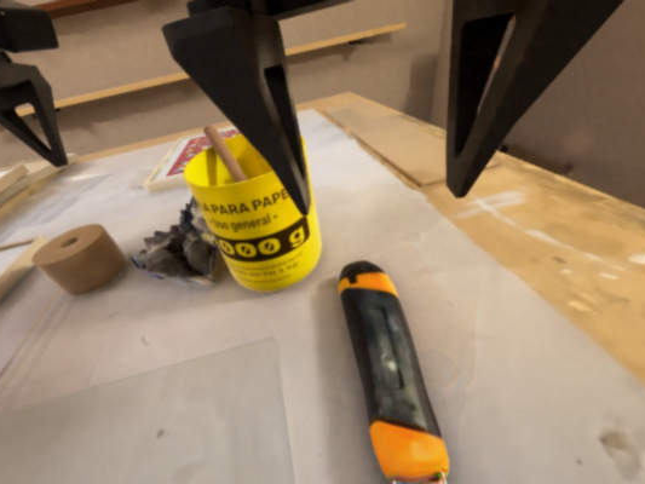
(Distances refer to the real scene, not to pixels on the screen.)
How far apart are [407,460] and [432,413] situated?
26 mm

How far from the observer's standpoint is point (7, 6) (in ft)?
0.480

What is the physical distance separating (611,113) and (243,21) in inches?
44.25

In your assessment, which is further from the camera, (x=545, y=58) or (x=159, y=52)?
(x=159, y=52)

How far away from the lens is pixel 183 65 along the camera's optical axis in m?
0.067

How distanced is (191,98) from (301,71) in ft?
2.342

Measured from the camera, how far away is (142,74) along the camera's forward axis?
1441 mm

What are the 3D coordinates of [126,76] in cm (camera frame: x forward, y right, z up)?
(142.5, -114.1, 95.1)

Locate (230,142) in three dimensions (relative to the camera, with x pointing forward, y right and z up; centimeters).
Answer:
(24.2, -8.9, 9.4)

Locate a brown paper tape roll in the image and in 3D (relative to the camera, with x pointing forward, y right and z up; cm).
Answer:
(94, 264), at (25.8, -24.1, -2.4)

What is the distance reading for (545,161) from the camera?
3.098ft

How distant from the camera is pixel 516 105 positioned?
3.19 inches

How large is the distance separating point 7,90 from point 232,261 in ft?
0.859

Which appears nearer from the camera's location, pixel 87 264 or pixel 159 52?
pixel 87 264

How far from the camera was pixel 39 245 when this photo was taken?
0.338 m

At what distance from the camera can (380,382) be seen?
0.152 metres

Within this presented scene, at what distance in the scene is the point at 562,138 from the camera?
902 millimetres

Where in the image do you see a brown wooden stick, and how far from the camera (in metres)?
(213, 138), 0.222 metres

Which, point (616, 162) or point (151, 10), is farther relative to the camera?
point (151, 10)
